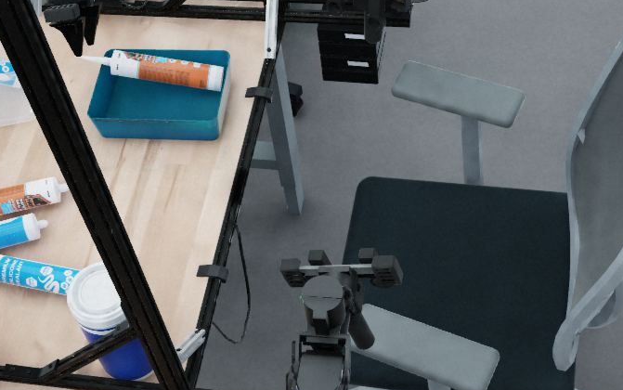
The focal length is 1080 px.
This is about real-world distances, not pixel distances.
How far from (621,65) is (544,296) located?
19.29 inches

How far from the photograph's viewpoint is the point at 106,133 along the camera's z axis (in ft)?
6.79

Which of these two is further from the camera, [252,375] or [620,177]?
[252,375]

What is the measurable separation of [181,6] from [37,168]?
0.47 meters

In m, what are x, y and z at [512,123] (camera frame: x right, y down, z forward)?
(0.394, -0.141, 2.149)

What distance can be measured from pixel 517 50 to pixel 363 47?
3.749 feet

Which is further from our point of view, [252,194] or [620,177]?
[252,194]

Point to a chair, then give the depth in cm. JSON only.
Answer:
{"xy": [506, 273], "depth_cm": 220.2}

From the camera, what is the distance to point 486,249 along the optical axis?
88.24 inches

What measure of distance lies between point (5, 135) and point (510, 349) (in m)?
1.07

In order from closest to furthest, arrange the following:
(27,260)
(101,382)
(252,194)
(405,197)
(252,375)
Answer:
1. (101,382)
2. (27,260)
3. (405,197)
4. (252,375)
5. (252,194)

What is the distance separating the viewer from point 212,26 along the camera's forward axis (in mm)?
2241

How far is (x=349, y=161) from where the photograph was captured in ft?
10.05

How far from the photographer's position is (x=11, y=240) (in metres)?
1.93

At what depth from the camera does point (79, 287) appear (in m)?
1.64

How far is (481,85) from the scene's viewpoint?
2.20 m

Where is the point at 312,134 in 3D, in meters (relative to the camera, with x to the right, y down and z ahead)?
(0.002, -0.175, 3.134)

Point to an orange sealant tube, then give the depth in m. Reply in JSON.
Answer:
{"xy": [129, 69], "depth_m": 2.086}

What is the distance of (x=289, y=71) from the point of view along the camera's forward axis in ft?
10.79
